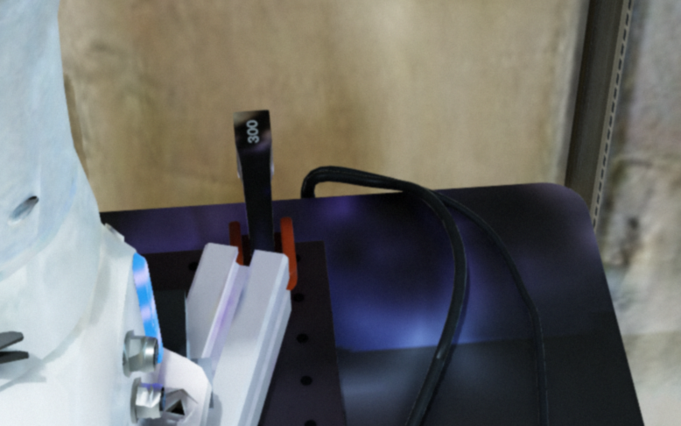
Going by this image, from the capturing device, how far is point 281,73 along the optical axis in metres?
1.110

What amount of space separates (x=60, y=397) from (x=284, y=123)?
1.967 ft

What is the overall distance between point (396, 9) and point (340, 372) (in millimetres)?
378

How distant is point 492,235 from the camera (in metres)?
0.826

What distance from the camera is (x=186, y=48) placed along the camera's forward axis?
108.2 centimetres

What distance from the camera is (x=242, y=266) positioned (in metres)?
0.766

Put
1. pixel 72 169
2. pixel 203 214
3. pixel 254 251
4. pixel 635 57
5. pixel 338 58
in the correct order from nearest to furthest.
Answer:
pixel 72 169 → pixel 254 251 → pixel 203 214 → pixel 635 57 → pixel 338 58

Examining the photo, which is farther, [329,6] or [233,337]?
[329,6]

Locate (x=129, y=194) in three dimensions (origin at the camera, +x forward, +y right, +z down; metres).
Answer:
(1.175, -0.153, -0.014)

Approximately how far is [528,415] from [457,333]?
0.191 ft

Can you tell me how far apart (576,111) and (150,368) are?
640mm

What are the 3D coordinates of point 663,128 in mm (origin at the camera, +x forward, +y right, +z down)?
(1076, 215, -56)

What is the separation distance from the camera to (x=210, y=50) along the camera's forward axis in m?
1.086

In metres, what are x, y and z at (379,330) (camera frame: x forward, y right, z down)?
(0.790, 0.019, 0.058)

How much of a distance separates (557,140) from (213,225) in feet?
1.410

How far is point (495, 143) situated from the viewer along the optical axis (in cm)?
119.1

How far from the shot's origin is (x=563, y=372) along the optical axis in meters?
0.772

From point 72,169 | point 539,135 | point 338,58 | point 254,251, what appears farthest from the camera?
point 539,135

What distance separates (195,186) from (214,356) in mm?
459

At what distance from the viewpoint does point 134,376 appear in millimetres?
630

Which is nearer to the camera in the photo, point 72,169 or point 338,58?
point 72,169

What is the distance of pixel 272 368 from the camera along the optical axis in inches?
29.77

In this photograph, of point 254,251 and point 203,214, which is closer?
point 254,251
